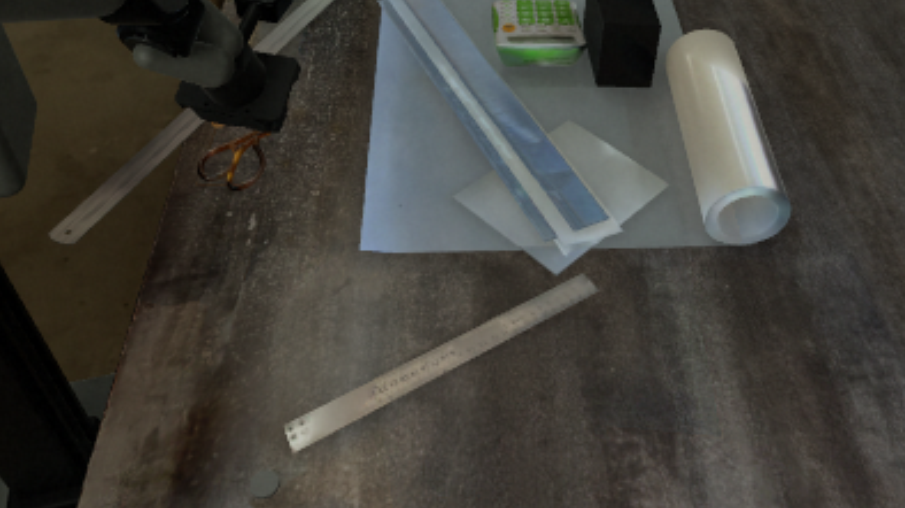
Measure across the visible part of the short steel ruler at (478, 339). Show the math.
Real size ≈ 30.3 cm
Endpoints: (289, 439), (591, 280)
Size in pixels = √((591 − 289)² + (439 − 280)²) = 341 px
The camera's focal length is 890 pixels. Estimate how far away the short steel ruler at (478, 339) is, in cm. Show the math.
Distance = focal length × real size / size in pixels = 890 × 30.3 / 341 = 79.1 cm
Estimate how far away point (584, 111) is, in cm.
102.8
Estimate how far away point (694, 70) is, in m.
0.972
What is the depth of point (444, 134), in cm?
98.7
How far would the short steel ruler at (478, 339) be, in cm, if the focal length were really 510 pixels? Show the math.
Distance = focal length × real size / size in pixels = 510 × 30.3 / 341 = 45.3 cm
